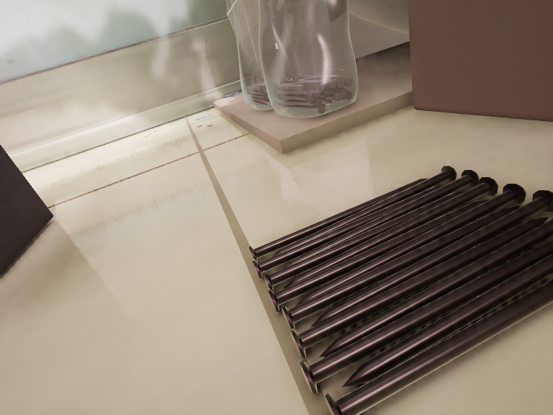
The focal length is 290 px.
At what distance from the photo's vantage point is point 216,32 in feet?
1.823

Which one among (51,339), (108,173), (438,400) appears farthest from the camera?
(108,173)

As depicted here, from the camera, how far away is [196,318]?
82 mm

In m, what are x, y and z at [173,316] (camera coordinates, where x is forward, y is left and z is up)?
(0.086, 0.031, -0.033)

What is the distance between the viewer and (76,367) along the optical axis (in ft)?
0.259

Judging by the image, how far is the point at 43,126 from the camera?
0.526 m

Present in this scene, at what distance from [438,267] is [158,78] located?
2.012ft

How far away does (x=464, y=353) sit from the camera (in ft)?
0.173

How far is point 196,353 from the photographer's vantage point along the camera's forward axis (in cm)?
7.2

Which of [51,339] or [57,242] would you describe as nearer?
[51,339]

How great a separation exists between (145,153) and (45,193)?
11.0cm

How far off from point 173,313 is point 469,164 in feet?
0.398

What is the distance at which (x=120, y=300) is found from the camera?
10.0 cm

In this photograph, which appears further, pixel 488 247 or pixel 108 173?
pixel 108 173

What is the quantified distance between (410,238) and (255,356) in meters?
0.053

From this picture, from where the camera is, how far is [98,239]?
15.4cm

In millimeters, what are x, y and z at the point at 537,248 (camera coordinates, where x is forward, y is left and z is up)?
(66, -60, -10)
